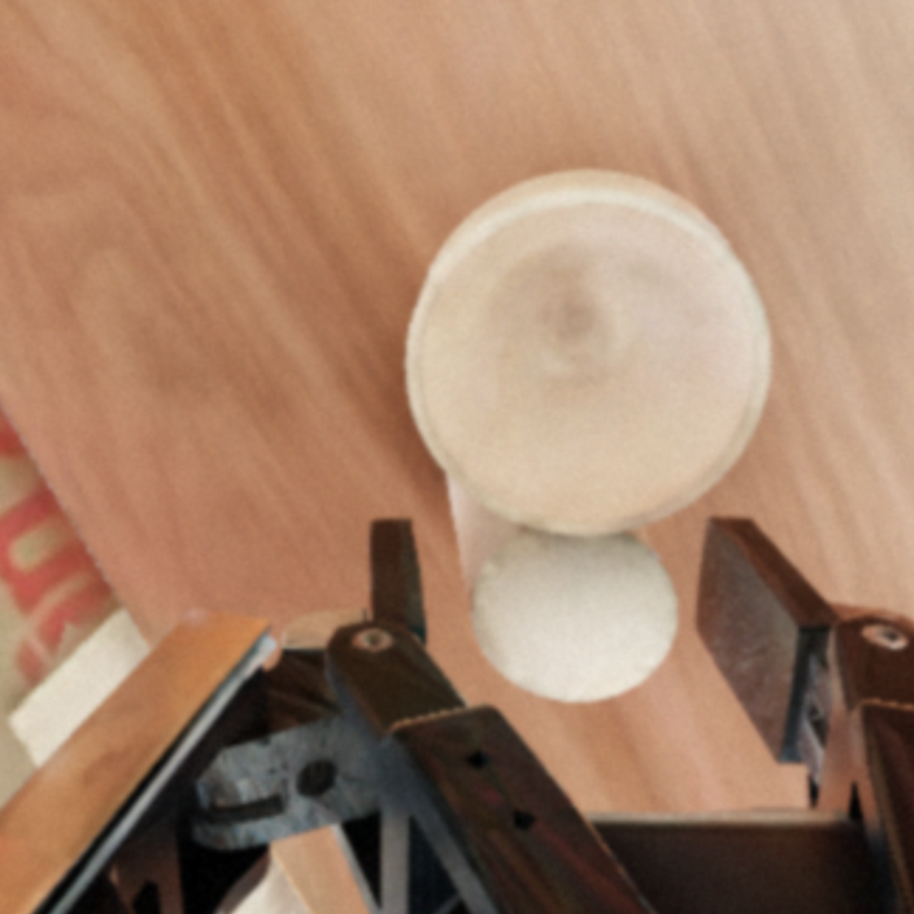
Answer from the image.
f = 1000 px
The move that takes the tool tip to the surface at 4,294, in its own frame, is eleven centimetres left, three centimetres up and six centimetres forward.
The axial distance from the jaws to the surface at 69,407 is six centimetres.
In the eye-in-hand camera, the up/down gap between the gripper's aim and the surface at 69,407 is one centimetre up.
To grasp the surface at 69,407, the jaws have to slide left.
